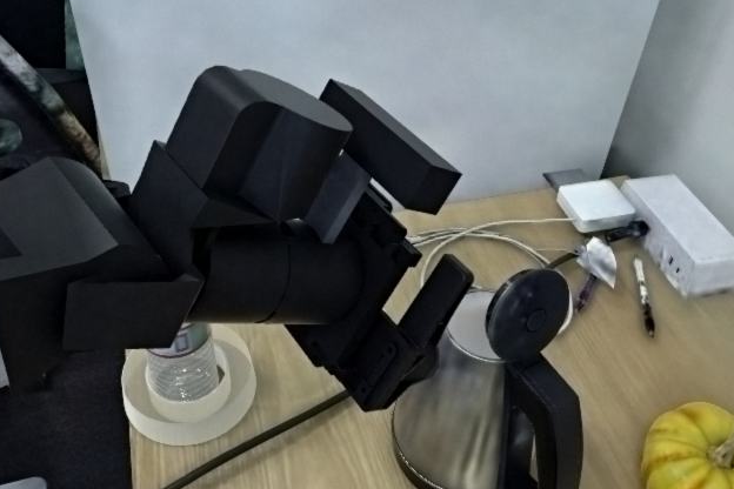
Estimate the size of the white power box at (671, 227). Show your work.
Physical span ≈ 19.4 cm
Endpoints: (627, 180), (731, 292)
Span in pixels = √((731 - 627)² + (292 - 180)²) = 153 px
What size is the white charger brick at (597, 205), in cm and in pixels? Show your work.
Physical span ≈ 8.8 cm
Endpoints: (563, 210), (628, 201)
Span in pixels = √((628 - 563)² + (210 - 201)²) = 66 px
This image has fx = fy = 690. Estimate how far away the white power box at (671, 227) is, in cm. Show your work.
Depth = focal length × physical span / span in pixels = 690 × 19.4 / 153 = 87.5 cm
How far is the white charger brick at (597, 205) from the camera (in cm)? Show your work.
Depth = focal length × physical span / span in pixels = 690 × 8.8 / 66 = 92.0 cm
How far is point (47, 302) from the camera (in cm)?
25.2
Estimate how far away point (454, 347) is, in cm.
55.6
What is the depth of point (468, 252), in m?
0.91
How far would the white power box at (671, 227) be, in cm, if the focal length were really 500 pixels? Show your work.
Depth = focal length × physical span / span in pixels = 500 × 19.4 / 153 = 63.4 cm
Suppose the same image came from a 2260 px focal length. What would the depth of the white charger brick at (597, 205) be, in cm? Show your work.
Depth = focal length × physical span / span in pixels = 2260 × 8.8 / 66 = 301.3 cm
